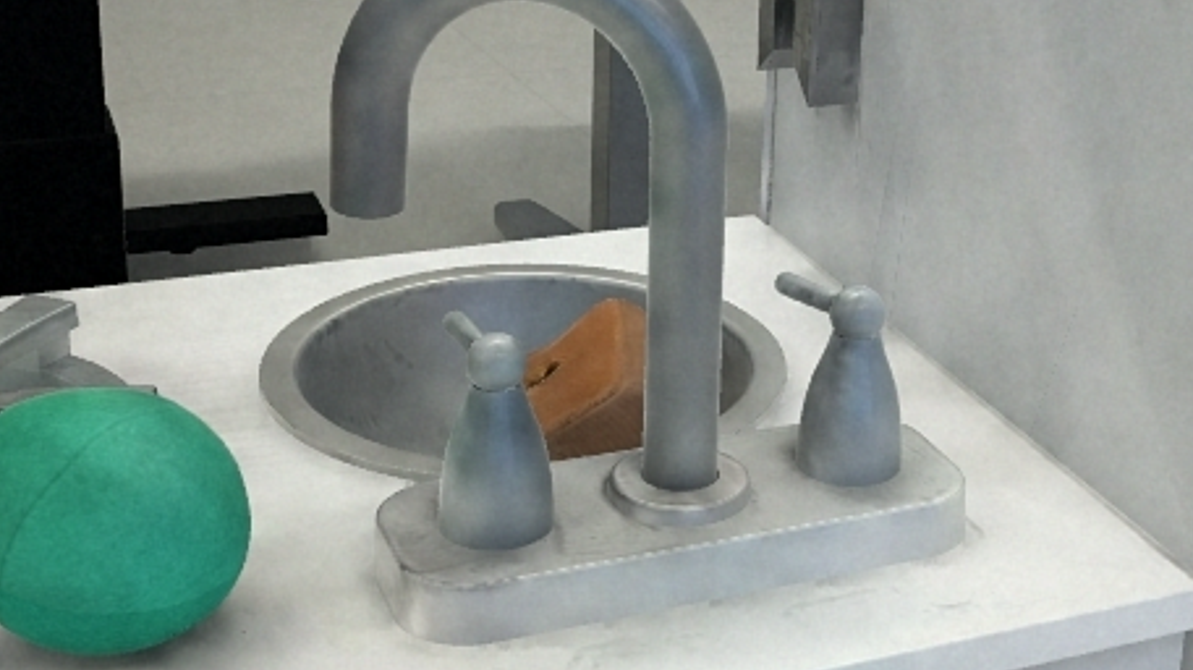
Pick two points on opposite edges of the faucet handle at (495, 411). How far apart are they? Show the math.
True size ~ 5.4 cm
Edges: (495, 333), (495, 548)
Size in pixels = 548 - 333 = 215 px
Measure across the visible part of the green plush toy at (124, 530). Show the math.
True size ~ 6.2 cm
Edges: (124, 385), (124, 653)
Size in pixels = 653 - 385 = 268 px
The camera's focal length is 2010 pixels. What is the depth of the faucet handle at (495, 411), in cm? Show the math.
Distance from the camera = focal length * true size / size in pixels = 2010 * 5.4 / 215 = 50.5 cm
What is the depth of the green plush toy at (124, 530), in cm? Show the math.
Distance from the camera = focal length * true size / size in pixels = 2010 * 6.2 / 268 = 46.5 cm
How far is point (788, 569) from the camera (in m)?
0.52
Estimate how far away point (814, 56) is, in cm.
68.2
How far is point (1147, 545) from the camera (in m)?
0.55
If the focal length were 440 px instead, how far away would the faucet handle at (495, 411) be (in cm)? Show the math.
Distance from the camera = focal length * true size / size in pixels = 440 * 5.4 / 215 = 11.1 cm
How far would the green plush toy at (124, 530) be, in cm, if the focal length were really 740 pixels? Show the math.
Distance from the camera = focal length * true size / size in pixels = 740 * 6.2 / 268 = 17.1 cm
